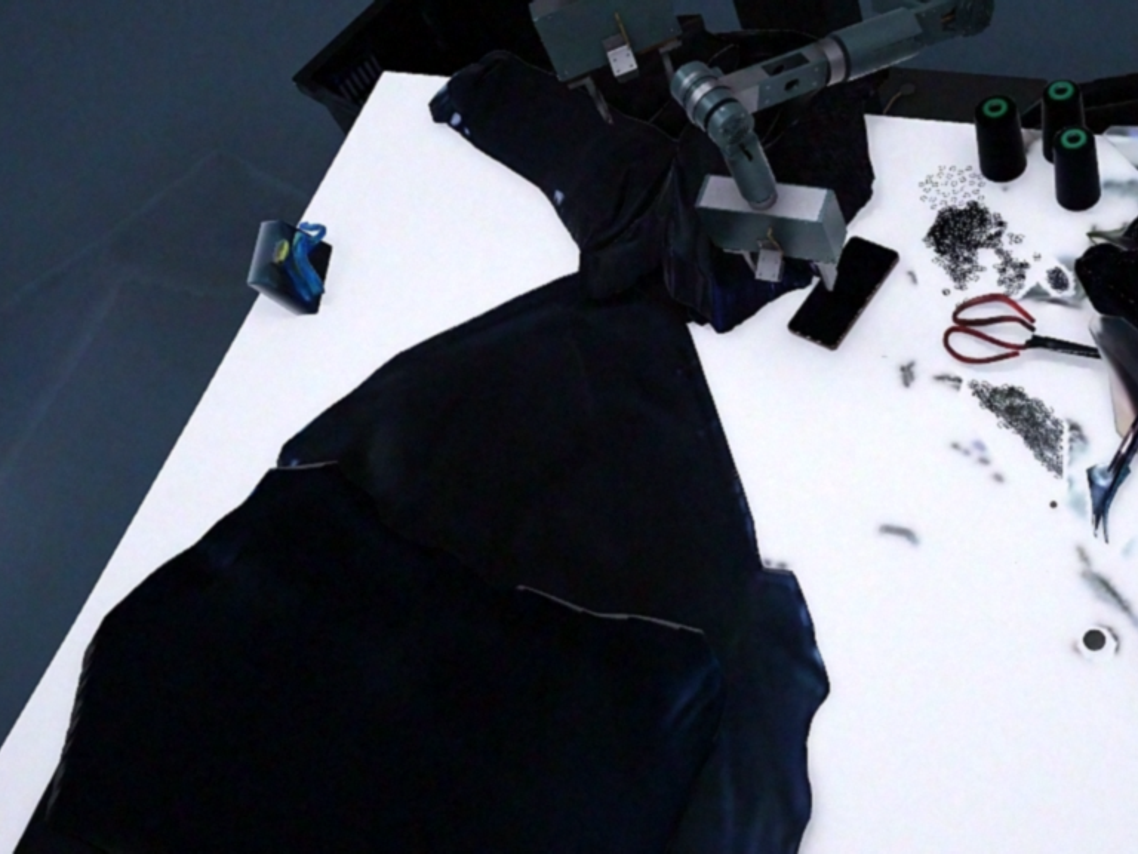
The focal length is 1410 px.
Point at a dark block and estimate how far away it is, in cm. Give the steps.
Position in the image: (304, 263)
Edges: (253, 256), (327, 274)
Apparent size = sqrt((327 - 253)^2 + (274 - 256)^2) = 76 px
Physical size: about 10.4 cm
Distance from the camera = focal length * physical size / apparent size = 1410 * 10.4 / 76 = 192.9 cm
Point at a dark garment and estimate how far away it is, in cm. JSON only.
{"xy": [621, 515], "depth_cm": 166.5}
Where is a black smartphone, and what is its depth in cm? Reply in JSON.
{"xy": [849, 289], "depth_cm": 175.4}
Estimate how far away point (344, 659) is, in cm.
158.3
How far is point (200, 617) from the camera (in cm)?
167.0
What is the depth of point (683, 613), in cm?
157.5
